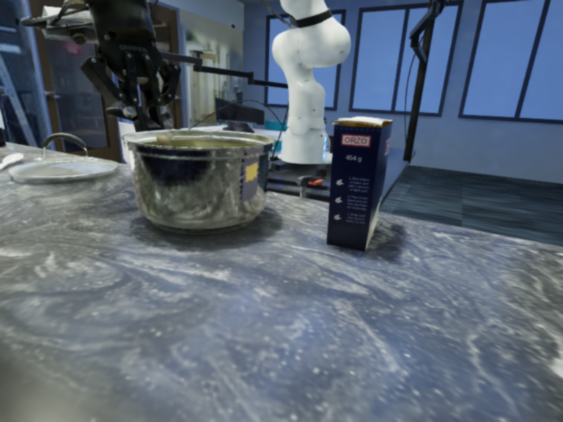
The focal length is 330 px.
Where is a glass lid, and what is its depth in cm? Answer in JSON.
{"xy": [48, 169], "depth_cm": 53.7}
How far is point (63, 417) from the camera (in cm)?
15.5
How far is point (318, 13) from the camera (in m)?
0.86
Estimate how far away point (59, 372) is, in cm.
18.0
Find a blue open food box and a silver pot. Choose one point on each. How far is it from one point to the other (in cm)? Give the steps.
Blue open food box: at (363, 171), depth ≈ 31.9 cm
Silver pot: at (174, 164), depth ≈ 32.3 cm
Offset across the image ≈ 18.5 cm
Depth offset = 32.3 - 31.9 = 0.4 cm
Distance = √(offset across the image² + depth offset²) = √(18.5² + 0.4²) = 18.5 cm
